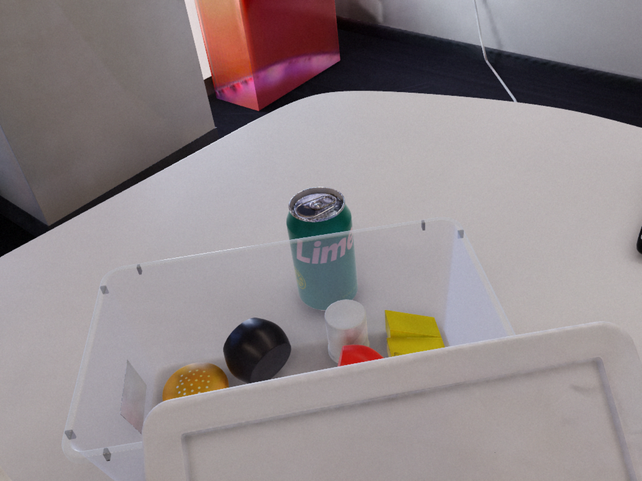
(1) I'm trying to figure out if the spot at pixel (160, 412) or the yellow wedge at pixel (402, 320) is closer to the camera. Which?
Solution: spot at pixel (160, 412)
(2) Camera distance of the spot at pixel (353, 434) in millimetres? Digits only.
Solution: 404
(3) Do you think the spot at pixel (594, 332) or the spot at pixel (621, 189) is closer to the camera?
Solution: spot at pixel (594, 332)
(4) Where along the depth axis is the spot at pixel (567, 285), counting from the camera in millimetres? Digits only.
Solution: 637
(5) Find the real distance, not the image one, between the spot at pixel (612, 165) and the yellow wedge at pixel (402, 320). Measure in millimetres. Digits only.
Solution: 399
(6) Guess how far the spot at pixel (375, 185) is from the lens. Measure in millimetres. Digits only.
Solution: 814
